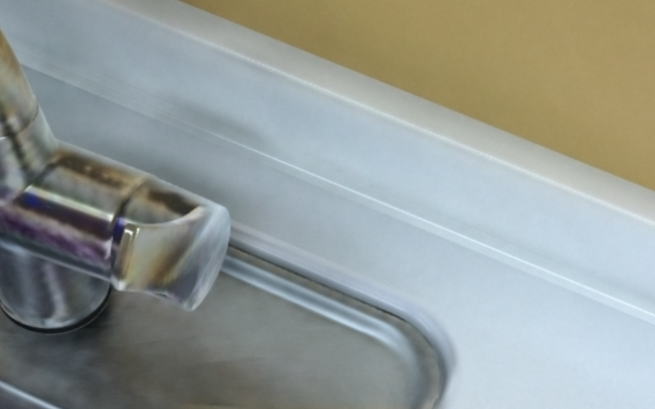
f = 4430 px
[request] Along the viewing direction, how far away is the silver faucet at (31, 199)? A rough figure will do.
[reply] I'd say 1.9 m.
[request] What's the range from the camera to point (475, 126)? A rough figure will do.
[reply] Around 1.9 m.
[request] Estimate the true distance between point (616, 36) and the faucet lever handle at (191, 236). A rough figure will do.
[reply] Best guess: 0.2 m.
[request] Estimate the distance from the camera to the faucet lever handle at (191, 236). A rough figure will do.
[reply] The faucet lever handle at (191, 236) sits about 1.8 m away.
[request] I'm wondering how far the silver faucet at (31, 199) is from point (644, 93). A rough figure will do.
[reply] I'd say 0.3 m.
